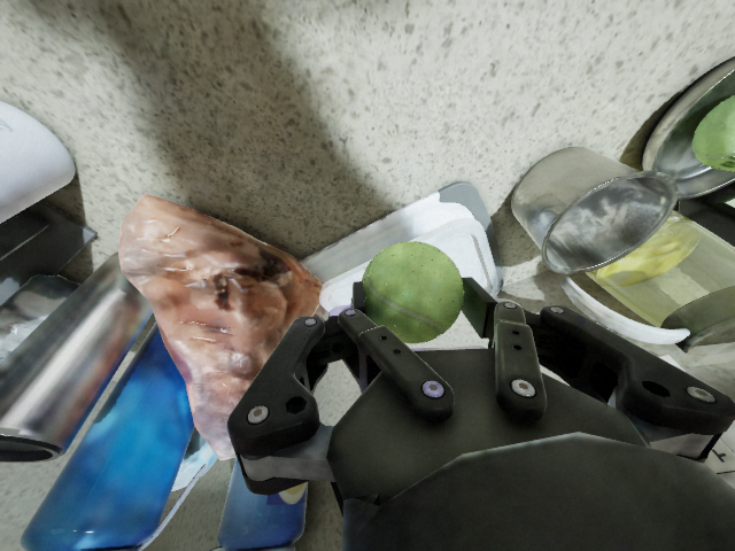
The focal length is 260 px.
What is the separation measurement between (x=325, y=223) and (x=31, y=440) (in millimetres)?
281

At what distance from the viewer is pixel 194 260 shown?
0.26 meters

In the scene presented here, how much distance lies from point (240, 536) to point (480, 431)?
334mm

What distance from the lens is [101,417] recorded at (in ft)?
0.84

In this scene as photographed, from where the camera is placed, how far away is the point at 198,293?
261 millimetres

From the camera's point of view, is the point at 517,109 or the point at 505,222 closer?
the point at 517,109

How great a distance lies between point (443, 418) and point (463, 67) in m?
0.25

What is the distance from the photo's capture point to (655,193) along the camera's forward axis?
220 mm

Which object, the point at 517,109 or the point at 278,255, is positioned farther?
the point at 278,255

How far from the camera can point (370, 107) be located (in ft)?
0.72

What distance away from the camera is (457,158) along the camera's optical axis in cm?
25.4

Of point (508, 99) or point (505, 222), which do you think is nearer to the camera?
point (508, 99)

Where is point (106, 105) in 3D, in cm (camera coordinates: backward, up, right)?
(-20.4, 13.6, -20.8)

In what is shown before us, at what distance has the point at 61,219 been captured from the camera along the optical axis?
0.855 feet

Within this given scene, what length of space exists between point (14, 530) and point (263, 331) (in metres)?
0.46

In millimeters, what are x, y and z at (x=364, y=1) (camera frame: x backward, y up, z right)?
(-175, 187, -2)

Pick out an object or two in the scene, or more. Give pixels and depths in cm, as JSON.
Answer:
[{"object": "cup", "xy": [588, 233], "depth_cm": 27.7}, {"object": "white plastic tray", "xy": [364, 240], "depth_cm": 30.5}]

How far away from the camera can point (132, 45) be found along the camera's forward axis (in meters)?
0.18
